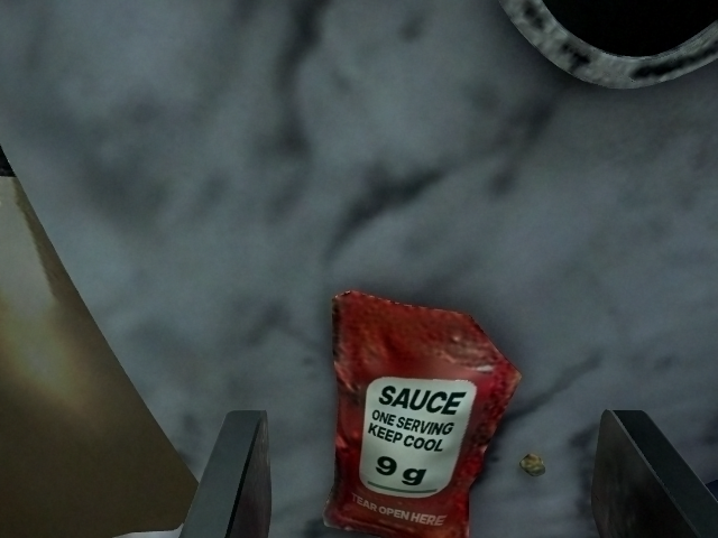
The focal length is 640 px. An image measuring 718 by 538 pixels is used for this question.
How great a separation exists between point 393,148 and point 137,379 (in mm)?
77

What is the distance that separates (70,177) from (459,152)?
0.074 m

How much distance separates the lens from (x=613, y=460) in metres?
0.104

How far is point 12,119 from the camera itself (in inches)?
4.57

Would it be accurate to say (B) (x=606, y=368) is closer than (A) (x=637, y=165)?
No

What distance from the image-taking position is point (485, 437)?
0.146 metres

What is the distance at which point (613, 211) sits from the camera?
0.409ft

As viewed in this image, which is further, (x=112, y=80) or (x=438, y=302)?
(x=438, y=302)

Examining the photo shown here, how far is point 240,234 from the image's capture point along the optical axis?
0.417 ft

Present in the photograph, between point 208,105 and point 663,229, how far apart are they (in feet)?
0.298

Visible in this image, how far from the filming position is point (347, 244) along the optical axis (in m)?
0.128

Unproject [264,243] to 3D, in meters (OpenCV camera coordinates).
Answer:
(-0.019, -0.005, 0.128)

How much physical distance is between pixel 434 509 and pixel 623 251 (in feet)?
0.241

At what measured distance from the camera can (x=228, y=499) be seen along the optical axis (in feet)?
0.280

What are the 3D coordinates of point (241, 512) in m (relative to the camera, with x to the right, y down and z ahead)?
(-0.016, 0.033, 0.086)

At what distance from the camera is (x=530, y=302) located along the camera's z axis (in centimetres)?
13.4

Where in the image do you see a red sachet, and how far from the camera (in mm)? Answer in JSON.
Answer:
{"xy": [429, 376], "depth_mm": 136}
